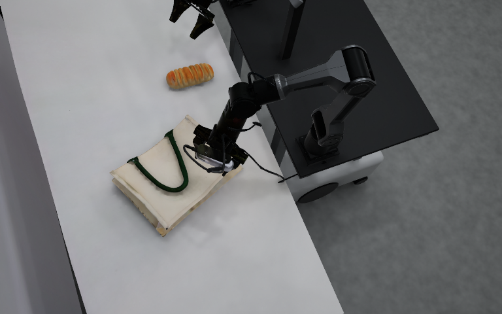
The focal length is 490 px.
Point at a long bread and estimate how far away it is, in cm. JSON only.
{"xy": [199, 76], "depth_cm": 158.2}
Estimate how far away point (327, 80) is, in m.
1.033
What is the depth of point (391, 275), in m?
2.166
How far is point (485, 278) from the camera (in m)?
2.198
